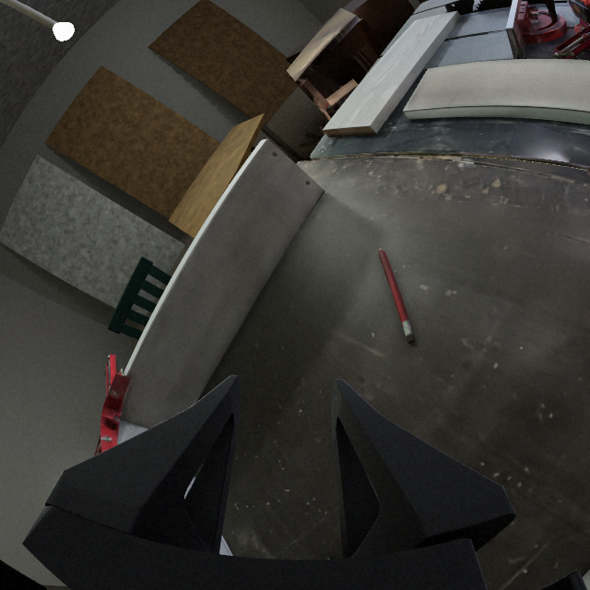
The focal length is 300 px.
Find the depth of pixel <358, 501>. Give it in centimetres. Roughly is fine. Close to 8 centimetres.
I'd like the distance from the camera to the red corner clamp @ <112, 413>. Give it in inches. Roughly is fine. It's 14 inches away.
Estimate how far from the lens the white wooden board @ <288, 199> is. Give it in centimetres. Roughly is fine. Roughly 42 centimetres.
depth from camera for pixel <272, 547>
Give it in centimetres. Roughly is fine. Close to 25 centimetres.
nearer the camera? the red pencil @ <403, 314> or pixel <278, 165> The red pencil @ <403, 314> is nearer.
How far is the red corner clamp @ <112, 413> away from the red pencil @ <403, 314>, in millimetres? About 412 millimetres.
